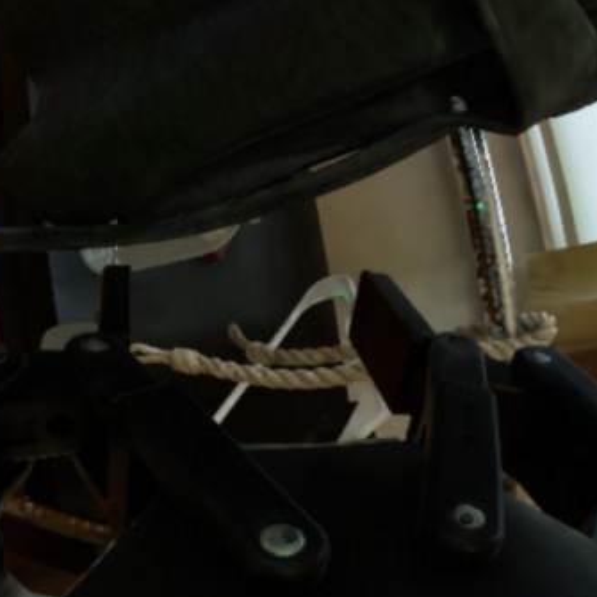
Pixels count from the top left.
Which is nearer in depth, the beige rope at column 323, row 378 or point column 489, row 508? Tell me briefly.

Point column 489, row 508 is closer to the camera.

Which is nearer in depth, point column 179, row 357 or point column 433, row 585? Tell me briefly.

Point column 433, row 585 is closer to the camera.

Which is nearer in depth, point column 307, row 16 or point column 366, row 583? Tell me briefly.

Point column 366, row 583 is closer to the camera.

